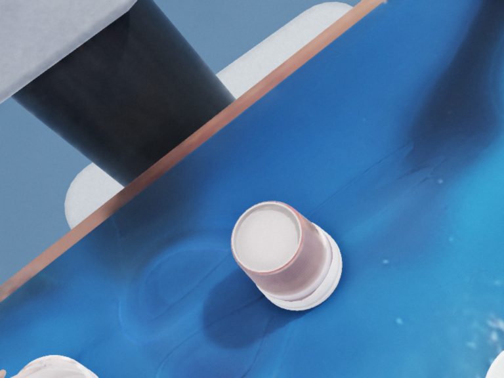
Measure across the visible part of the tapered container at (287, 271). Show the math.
Real size ≈ 5.6 cm
Opposite edges: (256, 284), (316, 224)
Apparent size = sqrt((316 - 256)^2 + (284 - 224)^2) = 85 px
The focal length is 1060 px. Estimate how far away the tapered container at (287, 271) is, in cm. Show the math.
Distance from the camera = focal length * real size / apparent size = 1060 * 5.6 / 85 = 69.8 cm
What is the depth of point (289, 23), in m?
1.398
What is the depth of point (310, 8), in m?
1.398
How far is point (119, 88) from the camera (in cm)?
77.8
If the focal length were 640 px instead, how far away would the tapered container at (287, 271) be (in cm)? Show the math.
Distance from the camera = focal length * real size / apparent size = 640 * 5.6 / 85 = 42.2 cm
